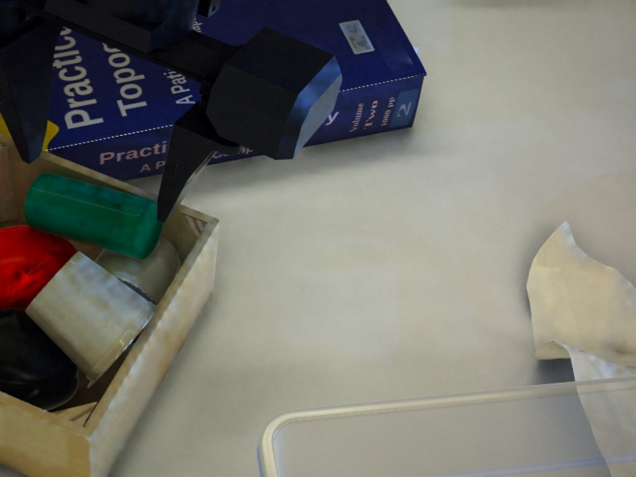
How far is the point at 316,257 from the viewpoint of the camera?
647 mm

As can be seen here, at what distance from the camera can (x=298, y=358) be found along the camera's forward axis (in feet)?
1.991

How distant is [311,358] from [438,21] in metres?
0.278

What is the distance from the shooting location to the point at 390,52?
2.247ft

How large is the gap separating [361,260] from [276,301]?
5.6 cm

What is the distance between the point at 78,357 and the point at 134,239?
0.062 meters

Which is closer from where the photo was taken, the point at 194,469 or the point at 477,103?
the point at 194,469

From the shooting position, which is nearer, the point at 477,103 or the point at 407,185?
the point at 407,185

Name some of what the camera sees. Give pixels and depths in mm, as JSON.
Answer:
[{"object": "coffee pod", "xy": [94, 303], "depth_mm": 528}, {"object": "green cylinder", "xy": [94, 224], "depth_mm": 564}]

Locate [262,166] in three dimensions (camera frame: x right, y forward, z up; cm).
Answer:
(-3.2, 68.2, 4.1)

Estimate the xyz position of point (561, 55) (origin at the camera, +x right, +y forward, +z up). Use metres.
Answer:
(0.158, 0.773, 0.119)

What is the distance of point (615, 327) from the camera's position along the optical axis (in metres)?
0.628

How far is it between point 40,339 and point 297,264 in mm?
158

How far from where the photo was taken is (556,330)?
636 mm

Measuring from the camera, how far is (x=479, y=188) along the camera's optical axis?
2.276 ft

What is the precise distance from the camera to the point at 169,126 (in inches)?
24.96

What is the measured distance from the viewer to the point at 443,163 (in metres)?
0.702
